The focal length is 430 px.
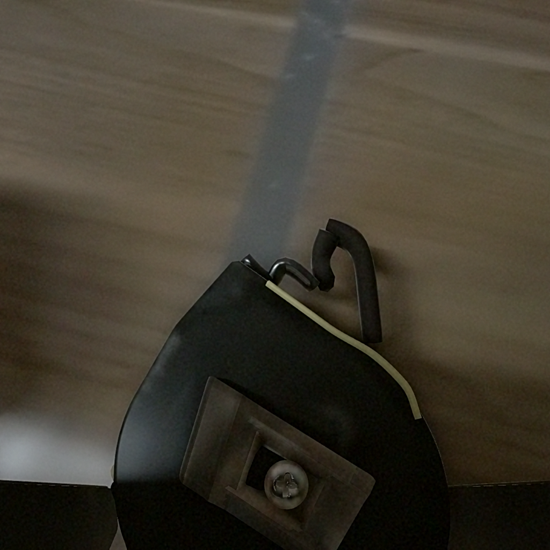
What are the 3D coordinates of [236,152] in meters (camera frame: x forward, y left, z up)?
(0.152, 0.013, 0.043)

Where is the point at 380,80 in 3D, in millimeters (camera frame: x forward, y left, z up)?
(163, -39, 73)

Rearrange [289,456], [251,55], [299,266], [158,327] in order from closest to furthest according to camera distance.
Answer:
[289,456], [299,266], [158,327], [251,55]

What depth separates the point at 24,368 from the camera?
12.6cm

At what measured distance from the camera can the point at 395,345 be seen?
128 millimetres

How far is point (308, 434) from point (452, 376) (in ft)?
0.183

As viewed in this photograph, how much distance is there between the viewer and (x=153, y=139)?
0.154 metres

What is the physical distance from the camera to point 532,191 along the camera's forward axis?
0.146 m

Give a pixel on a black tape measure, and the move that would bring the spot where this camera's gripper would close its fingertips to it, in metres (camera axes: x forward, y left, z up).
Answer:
[354, 448], offset (-0.012, -0.016, 0.018)

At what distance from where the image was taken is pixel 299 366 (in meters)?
0.095

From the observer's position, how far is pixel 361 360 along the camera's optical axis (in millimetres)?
97

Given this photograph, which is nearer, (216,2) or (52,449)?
(52,449)

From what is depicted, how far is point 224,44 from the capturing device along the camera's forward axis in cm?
17.0

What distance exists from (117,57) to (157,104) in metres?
0.029

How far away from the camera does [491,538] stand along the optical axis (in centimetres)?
7.6

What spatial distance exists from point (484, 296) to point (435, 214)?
1.19 inches

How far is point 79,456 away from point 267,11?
174 millimetres

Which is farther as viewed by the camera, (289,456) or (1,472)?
(1,472)
